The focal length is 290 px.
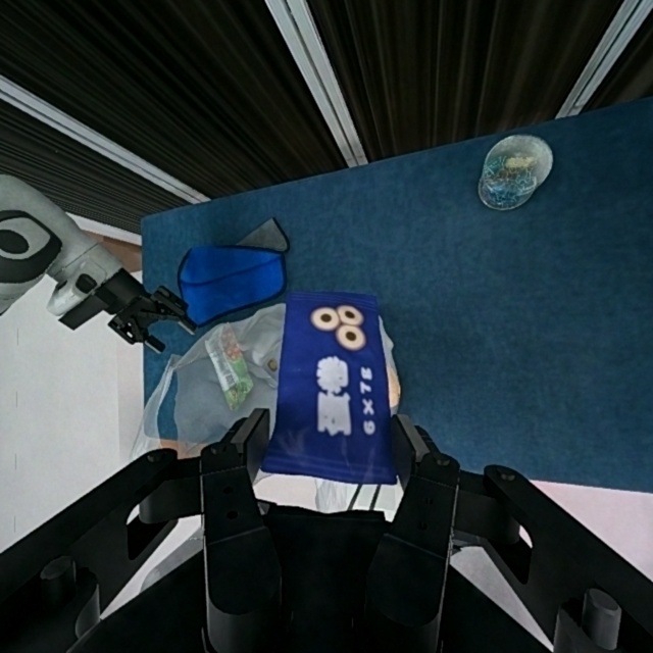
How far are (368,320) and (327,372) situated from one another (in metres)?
0.050

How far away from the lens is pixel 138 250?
1454mm

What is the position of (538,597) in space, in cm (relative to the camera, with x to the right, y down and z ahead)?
(5.2, 6.7, 7.2)

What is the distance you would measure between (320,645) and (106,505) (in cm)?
6.2

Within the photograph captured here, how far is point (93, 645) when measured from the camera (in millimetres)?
46

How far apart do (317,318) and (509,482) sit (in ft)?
0.402

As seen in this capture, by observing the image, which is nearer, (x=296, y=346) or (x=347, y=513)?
(x=347, y=513)

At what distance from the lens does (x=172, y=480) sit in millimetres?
93

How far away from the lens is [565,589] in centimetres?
6.5

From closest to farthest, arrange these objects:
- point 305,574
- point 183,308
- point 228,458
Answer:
point 305,574 < point 228,458 < point 183,308

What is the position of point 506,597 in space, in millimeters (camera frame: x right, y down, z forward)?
(269, 405, 434)

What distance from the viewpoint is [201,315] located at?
723 mm

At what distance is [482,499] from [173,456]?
3.94 inches

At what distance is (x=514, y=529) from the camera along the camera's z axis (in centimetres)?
8.9

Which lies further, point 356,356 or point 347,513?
point 356,356

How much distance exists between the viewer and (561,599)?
0.216 ft

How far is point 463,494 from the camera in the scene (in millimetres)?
93
